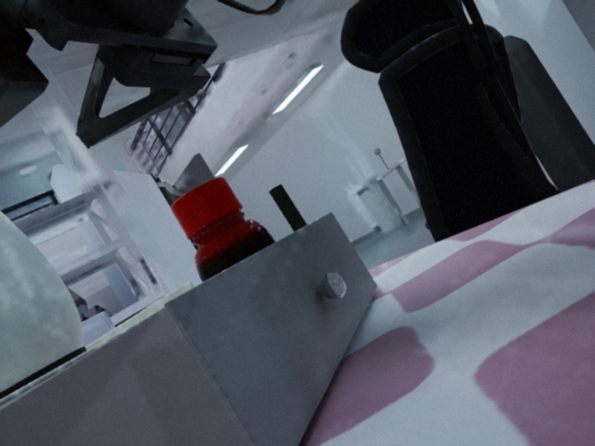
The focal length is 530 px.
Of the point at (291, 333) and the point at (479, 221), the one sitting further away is the point at (479, 221).
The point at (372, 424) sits 162 mm from the camera.
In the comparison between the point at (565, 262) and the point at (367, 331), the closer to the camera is the point at (565, 262).
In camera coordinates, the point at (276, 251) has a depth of 244 mm.
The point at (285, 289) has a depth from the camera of 229 mm.
